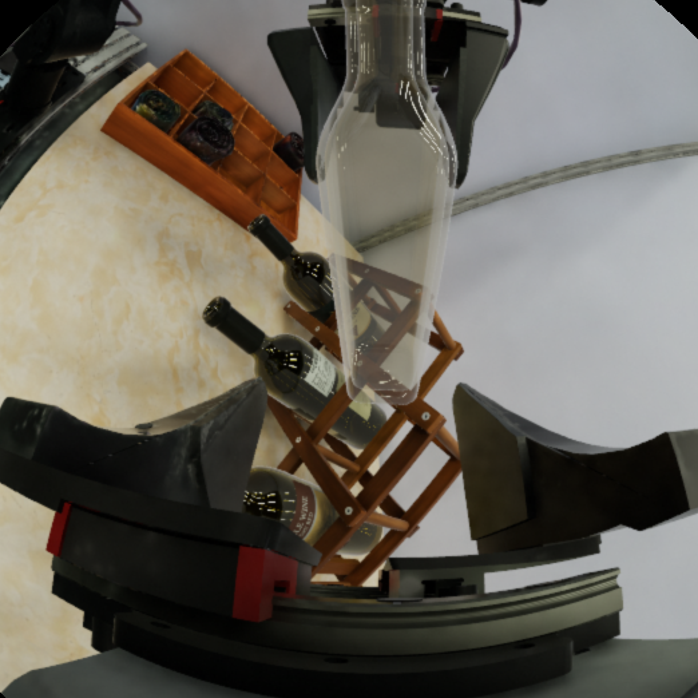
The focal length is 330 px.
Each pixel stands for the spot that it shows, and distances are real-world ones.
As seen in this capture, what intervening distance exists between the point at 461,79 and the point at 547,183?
757 mm

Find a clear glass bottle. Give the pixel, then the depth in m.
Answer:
(399, 277), 0.148 m

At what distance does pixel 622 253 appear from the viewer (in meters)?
0.496

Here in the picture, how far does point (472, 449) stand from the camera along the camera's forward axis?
0.384 feet

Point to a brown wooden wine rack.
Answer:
(333,488)

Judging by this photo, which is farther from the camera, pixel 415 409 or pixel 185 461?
pixel 415 409

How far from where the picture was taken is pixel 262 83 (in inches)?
18.36

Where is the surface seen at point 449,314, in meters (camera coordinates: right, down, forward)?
(0.214, -0.074, 0.676)

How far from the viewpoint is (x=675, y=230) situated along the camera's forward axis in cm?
42.8

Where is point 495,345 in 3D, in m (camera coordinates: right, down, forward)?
(0.285, -0.010, 0.599)

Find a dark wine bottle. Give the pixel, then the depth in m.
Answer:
(301,381), 0.340 m

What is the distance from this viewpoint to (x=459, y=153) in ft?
0.368

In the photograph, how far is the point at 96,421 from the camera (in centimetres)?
22.9

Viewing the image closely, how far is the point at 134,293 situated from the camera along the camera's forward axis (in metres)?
0.296

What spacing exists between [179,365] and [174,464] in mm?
287

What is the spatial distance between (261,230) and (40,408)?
1.264 feet

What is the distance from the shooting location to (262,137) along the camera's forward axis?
1.851 feet

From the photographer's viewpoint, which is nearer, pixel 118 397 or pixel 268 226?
pixel 118 397

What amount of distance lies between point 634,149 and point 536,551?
0.977m

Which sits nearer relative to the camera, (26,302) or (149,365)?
(26,302)
